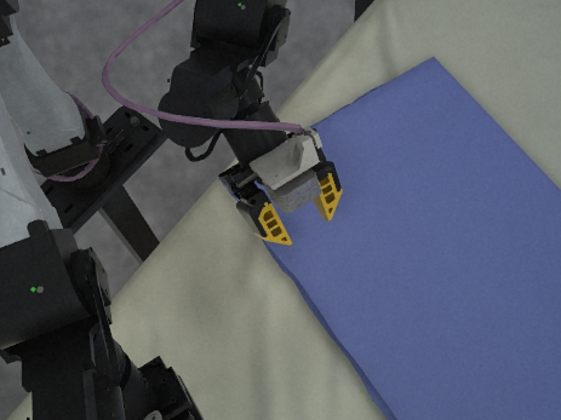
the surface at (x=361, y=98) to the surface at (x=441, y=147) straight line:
12 centimeters
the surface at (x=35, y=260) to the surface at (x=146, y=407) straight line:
18 centimeters
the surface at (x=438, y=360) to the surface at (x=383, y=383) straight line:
6 centimeters
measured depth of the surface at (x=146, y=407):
53 centimeters
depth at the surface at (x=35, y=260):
42 centimeters
